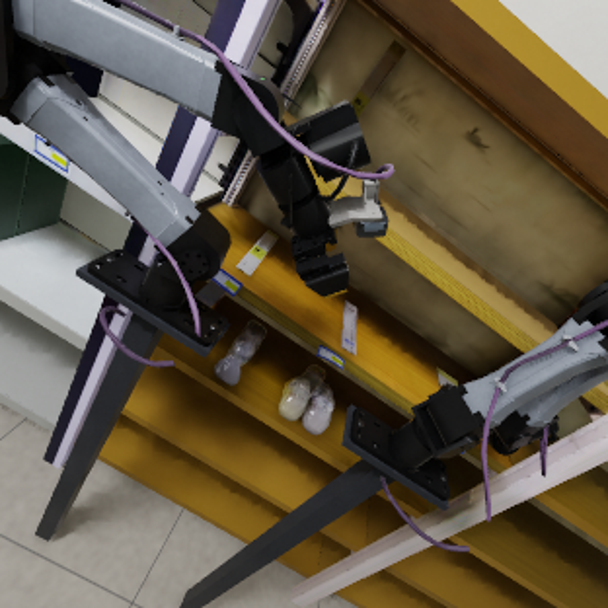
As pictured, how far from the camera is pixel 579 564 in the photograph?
112.1cm

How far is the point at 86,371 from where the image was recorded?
890mm

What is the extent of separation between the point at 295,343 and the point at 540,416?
0.720 metres

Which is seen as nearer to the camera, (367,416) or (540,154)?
(367,416)

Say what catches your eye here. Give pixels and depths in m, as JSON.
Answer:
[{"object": "plastic bag", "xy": [316, 414], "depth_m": 0.893}]

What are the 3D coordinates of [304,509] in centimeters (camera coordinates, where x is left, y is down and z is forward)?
(-0.9, 42.0, 71.4)

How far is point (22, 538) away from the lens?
100.5 cm

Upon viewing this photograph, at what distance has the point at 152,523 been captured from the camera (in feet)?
3.870

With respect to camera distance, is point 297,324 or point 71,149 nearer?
point 71,149

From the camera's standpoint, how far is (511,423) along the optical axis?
21.79 inches

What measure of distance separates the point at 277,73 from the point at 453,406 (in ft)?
2.524

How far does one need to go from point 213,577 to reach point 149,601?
0.260 m

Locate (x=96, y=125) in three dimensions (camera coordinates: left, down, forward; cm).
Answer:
(22.2, -19.4, 38.9)

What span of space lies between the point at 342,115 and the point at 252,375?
0.712 metres

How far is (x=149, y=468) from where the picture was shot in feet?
3.843

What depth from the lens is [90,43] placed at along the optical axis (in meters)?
0.333

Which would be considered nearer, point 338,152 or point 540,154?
point 338,152

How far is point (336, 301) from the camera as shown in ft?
2.868
